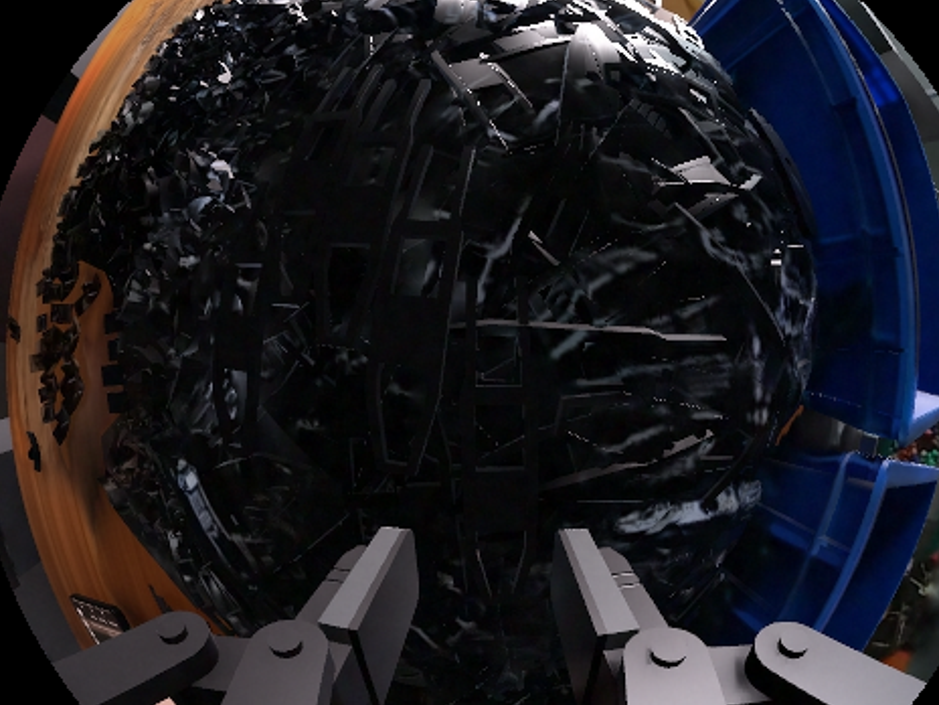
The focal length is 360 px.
Measured left/right from the fingertips, the point at (x=177, y=187) sits 6 in left.
Measured left/right from the fingertips, the point at (x=778, y=248) sits 5 in right.
Measured left/right from the fingertips, the point at (x=743, y=541) sits 5 in right.
Ignoring sideways offset, the long dark link near (x=502, y=487) is ahead of the fingertips along the gripper's pointing direction by 1 in.
The forward distance from the fingertips along the tool axis to the point at (x=743, y=541) is 3 in.
For the jaws to point directly at the long dark link near (x=502, y=487), the camera frame direction is up.
